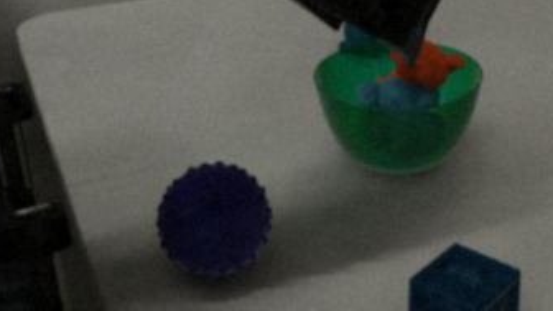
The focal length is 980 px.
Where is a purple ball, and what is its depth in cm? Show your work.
Location: (216, 237)
Edge pixels: (156, 226), (271, 213)
Apparent size = sqrt((271 - 156)**2 + (226 - 213)**2) = 116 px
Real size ~ 8.3 cm
Distance from the camera = focal length * real size / apparent size = 980 * 8.3 / 116 = 70.1 cm
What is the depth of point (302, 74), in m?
1.07
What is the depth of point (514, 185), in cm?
85.3
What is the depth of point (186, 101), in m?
1.01
